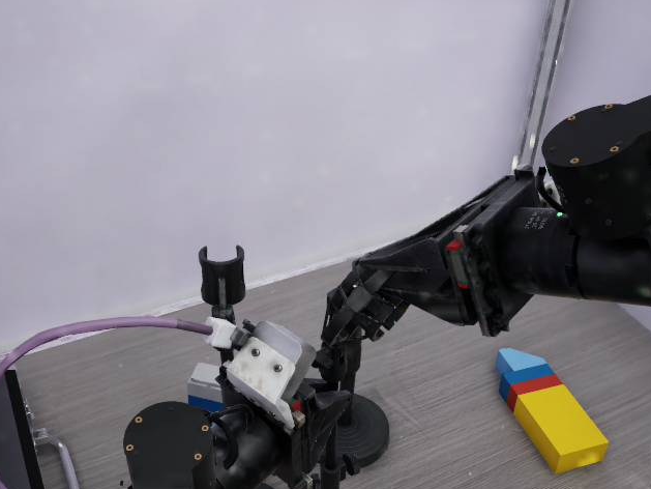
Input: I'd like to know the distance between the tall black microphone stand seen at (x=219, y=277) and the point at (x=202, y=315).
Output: About 45.5 centimeters
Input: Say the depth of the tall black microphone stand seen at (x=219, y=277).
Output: About 76.7 centimeters
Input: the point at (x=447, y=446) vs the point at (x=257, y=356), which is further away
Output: The point at (x=447, y=446)
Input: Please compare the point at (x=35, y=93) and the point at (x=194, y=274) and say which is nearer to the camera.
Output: The point at (x=35, y=93)
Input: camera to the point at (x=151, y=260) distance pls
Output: About 120.0 centimeters
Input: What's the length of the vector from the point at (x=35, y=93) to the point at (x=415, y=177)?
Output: About 59.4 centimeters
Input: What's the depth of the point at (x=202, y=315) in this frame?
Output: About 121.0 centimeters
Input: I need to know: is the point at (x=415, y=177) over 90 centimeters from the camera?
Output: Yep
